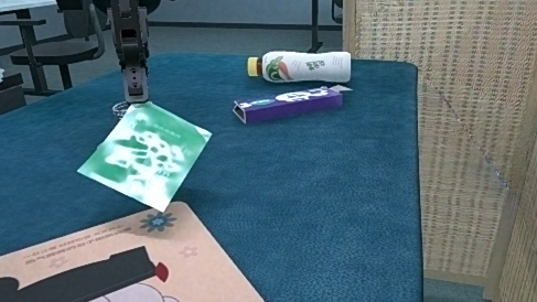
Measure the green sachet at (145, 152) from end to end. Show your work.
True span ≈ 8.5 cm
Endpoints: (109, 134), (187, 173)
Span in pixels = √((187 - 109)² + (173 - 134)²) = 87 px
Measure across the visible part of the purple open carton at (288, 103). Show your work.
True span ≈ 18.8 cm
Endpoints: (235, 113), (341, 95)
Span in pixels = √((341 - 235)² + (113 - 95)²) = 108 px
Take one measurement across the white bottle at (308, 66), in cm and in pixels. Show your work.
True span ≈ 19.3 cm
Endpoints: (257, 66), (350, 66)
Span in pixels = 350 - 257 = 93 px
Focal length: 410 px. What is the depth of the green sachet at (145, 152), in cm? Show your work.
Distance from the camera = focal length · true span / span in pixels = 410 · 8.5 / 87 = 40.1 cm
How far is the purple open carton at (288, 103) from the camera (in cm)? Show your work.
Distance from the camera = focal length · true span / span in pixels = 410 · 18.8 / 108 = 71.4 cm
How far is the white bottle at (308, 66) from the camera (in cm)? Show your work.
Distance from the camera = focal length · true span / span in pixels = 410 · 19.3 / 93 = 85.1 cm
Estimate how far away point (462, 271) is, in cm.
126.3
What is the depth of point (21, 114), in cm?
73.1
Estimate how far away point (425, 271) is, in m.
1.29
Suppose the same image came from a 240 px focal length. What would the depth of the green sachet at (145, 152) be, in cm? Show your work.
Distance from the camera = focal length · true span / span in pixels = 240 · 8.5 / 87 = 23.4 cm
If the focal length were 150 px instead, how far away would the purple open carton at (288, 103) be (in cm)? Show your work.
Distance from the camera = focal length · true span / span in pixels = 150 · 18.8 / 108 = 26.1 cm
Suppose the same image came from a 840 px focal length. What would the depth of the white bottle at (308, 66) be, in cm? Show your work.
Distance from the camera = focal length · true span / span in pixels = 840 · 19.3 / 93 = 174.3 cm
